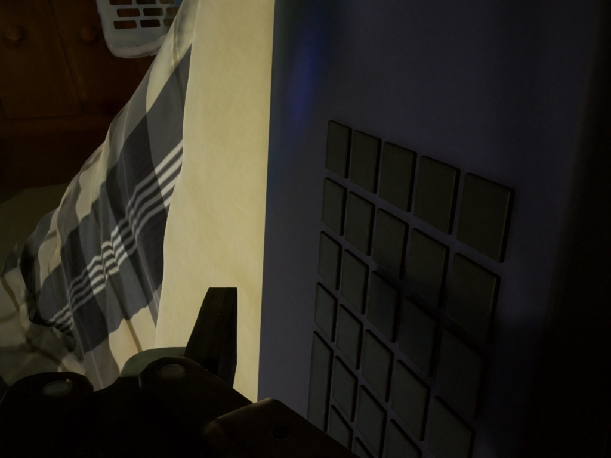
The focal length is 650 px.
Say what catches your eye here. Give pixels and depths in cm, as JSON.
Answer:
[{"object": "laundry basket", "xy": [114, 43], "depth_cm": 174.6}]

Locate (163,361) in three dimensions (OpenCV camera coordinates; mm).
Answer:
(-25, 24, 116)

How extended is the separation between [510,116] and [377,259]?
0.214ft

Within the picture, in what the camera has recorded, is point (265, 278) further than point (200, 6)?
No

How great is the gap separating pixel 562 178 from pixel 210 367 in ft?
0.24

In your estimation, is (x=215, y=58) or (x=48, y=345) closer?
(x=215, y=58)

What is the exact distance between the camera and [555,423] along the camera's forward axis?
134 millimetres

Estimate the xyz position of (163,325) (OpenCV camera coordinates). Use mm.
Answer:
(-97, 66, 440)

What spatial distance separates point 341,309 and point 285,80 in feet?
0.31

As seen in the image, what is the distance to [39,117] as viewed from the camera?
1734mm

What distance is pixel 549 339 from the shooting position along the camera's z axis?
0.13 meters

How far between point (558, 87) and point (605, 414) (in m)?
0.07

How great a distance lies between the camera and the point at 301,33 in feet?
0.76

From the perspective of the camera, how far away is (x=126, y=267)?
0.73 metres

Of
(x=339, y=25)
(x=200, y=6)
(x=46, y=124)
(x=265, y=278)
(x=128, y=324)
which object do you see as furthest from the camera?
(x=46, y=124)

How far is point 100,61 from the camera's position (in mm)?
1886

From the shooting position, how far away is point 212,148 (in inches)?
12.56

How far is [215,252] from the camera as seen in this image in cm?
34.3
